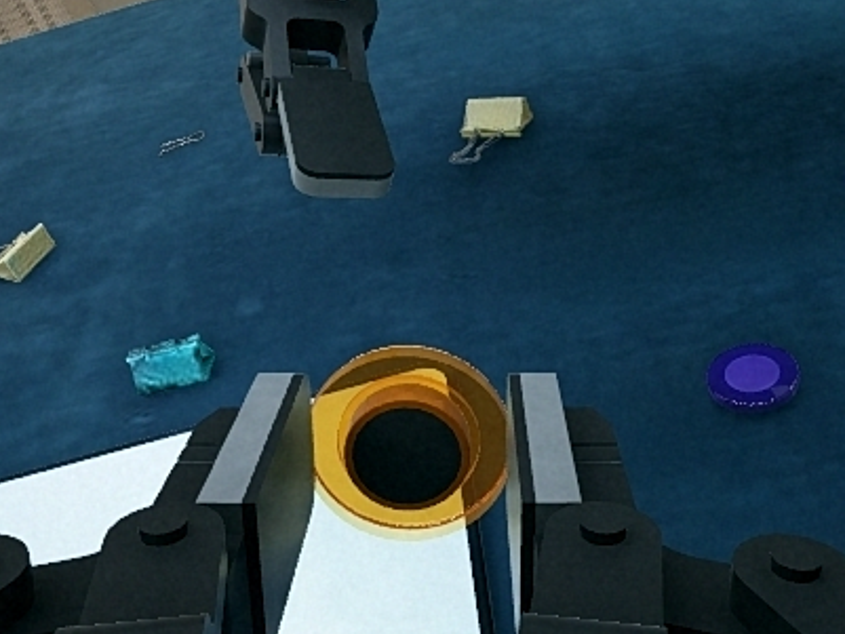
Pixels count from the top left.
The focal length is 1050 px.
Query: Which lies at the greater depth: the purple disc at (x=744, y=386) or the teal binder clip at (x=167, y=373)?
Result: The teal binder clip.
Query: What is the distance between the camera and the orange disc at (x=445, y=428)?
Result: 5.8 inches.
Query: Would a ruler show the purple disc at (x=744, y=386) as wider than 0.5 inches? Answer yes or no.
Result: Yes.
